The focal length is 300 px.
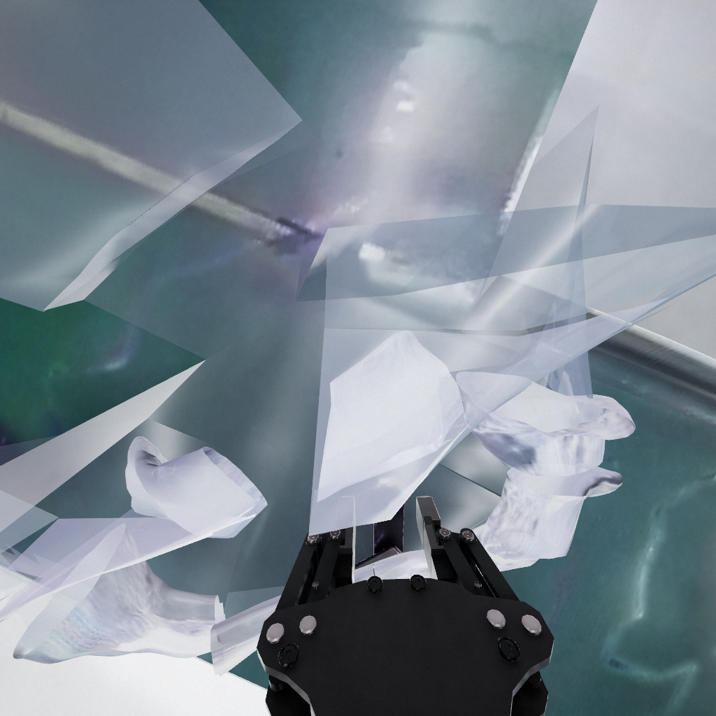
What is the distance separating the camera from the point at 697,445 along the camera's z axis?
0.187 metres

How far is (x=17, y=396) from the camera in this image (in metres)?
0.195

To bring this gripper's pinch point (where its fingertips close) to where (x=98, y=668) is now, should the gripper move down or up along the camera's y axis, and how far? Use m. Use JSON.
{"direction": "down", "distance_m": 0.109}

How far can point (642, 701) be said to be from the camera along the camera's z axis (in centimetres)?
18.0

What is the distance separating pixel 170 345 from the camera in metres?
0.195

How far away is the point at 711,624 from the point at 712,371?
15.4 centimetres

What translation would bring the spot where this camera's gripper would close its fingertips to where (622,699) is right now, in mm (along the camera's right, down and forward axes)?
(144, 122, 15)

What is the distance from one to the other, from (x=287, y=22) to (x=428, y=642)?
1.124 feet

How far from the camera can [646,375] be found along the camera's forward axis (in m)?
0.186

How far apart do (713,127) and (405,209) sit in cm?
149.5

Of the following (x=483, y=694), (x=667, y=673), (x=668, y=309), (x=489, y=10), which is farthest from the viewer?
(x=668, y=309)

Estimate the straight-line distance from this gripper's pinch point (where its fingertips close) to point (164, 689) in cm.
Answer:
18.0

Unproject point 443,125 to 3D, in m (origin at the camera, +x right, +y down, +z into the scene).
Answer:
(0.057, -0.155, 0.200)

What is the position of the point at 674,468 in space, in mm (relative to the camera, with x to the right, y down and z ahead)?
(197, 69, 187)

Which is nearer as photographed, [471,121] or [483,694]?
[483,694]

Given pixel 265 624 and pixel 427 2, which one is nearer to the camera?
pixel 265 624

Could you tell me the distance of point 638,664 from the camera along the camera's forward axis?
0.595 ft

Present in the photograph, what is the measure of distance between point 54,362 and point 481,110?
1.071 ft

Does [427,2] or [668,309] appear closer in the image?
[427,2]

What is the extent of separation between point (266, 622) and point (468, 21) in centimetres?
34.8

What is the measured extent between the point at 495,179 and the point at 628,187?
116.5cm

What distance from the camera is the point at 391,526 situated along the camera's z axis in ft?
0.569

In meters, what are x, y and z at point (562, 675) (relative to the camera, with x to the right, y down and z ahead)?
(0.124, 0.192, 0.182)

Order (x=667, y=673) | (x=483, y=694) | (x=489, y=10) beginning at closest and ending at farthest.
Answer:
(x=483, y=694)
(x=667, y=673)
(x=489, y=10)

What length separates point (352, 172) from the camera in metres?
0.199

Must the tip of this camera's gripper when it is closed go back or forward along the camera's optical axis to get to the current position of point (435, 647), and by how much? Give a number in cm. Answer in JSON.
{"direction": "back", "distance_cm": 7.6}

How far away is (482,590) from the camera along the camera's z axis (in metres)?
0.110
